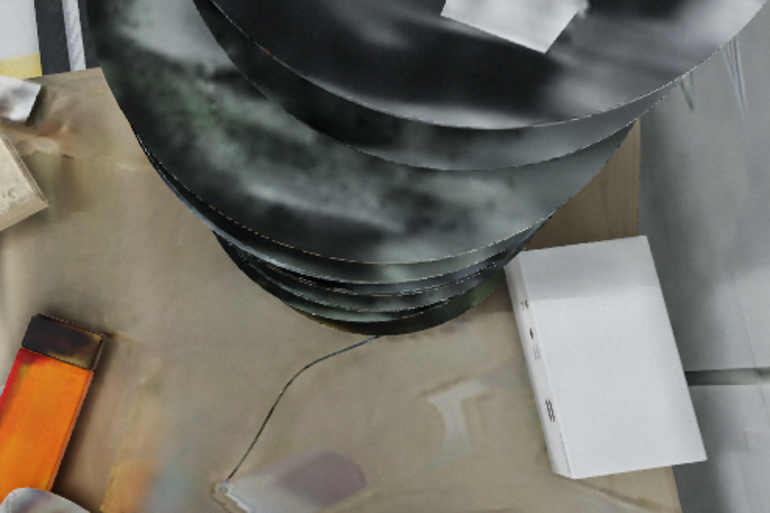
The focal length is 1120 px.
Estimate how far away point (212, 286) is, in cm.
69.3
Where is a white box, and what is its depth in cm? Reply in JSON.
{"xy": [600, 392], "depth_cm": 63.1}
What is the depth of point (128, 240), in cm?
69.9
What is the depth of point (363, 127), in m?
0.363
